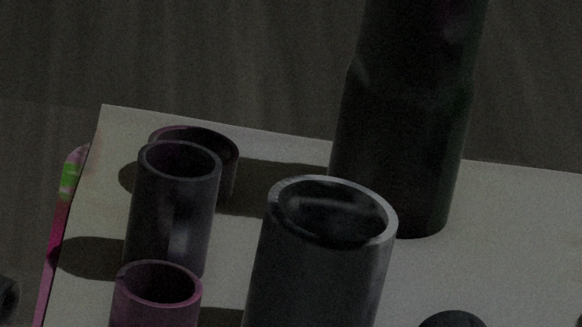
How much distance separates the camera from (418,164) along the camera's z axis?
0.64 meters

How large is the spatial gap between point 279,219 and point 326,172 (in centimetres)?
12.1

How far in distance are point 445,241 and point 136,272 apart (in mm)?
123

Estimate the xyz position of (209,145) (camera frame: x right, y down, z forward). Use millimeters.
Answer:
(-24, -5, 667)

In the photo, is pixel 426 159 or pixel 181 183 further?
pixel 426 159

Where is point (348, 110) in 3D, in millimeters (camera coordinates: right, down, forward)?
(17, -15, 648)

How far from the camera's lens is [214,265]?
2.048ft

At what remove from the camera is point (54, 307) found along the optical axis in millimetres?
592

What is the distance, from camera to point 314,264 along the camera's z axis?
56.2 centimetres

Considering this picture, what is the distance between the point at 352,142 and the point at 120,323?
0.381 ft

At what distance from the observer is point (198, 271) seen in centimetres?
61.4

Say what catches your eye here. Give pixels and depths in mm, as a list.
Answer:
- short wide gray coupling (342, 235): 592 mm

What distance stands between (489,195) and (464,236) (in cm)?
3.0

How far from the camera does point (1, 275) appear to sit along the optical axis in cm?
109.7

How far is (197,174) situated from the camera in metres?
0.61

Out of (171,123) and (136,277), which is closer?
(136,277)

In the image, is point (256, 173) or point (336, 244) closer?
point (336, 244)

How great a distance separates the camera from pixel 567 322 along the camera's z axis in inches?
24.77
